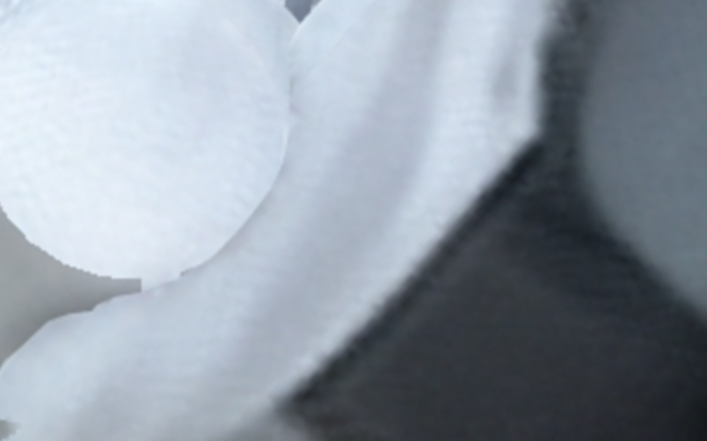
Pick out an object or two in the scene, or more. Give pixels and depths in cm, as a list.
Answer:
- white cylinder (86, 68): 34.2 cm

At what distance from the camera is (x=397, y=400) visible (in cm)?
33.8

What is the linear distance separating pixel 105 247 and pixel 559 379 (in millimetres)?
46

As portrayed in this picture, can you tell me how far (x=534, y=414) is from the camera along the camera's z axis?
339 mm

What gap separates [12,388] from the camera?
341 millimetres

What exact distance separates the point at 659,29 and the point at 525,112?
1.6 centimetres

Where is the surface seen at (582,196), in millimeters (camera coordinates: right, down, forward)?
(23, -2, 345)

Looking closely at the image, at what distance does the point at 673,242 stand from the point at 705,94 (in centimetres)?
1.6

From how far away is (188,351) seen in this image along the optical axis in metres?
0.337

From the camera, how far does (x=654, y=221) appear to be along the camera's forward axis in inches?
13.57

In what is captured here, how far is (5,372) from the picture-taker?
1.130ft

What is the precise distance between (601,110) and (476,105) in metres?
0.013

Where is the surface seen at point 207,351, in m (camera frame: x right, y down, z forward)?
(-0.014, 0.013, 0.338)

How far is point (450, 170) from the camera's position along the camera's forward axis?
344 mm

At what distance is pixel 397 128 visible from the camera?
34.5 cm
